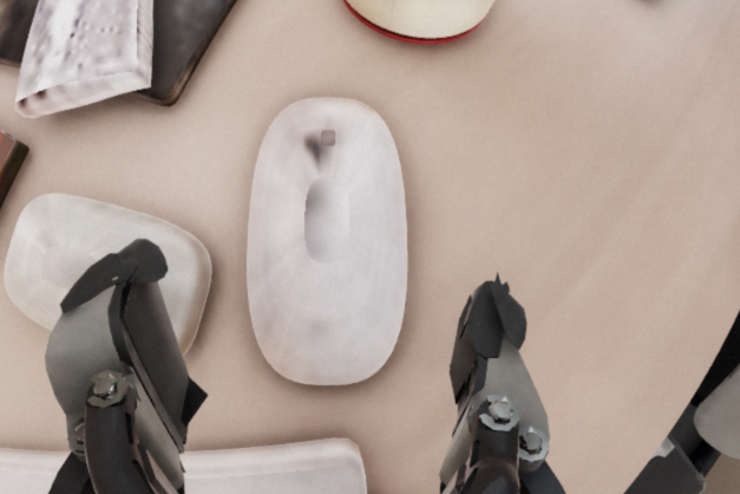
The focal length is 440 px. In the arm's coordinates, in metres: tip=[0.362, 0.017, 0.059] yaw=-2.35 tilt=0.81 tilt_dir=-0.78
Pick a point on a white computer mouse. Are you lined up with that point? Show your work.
White computer mouse: at (347, 322)
Where the gripper would land if lowered straight down: (321, 292)
Gap right in the picture ≈ 0.010 m
Gap up in the picture ≈ -0.011 m
Picture right, in the arm's axes = (cos(yaw), sin(yaw)) = (cos(-2.35), sin(-2.35)) = (-0.703, -0.711)
Picture up, in the arm's axes = (-sin(yaw), cos(yaw)) = (0.711, -0.703)
Move = gap right × picture right + gap up × picture up = 0.010 × (-0.703, -0.711) + (-0.011) × (0.711, -0.703) = (-0.015, 0.001) m
New position = tip + move = (0.362, 0.017) + (-0.015, 0.001) = (0.347, 0.018) m
Distance to move = √((-0.015)² + 0.001²) = 0.015 m
Lined up (within 0.02 m)? 0.015 < 0.02, so yes
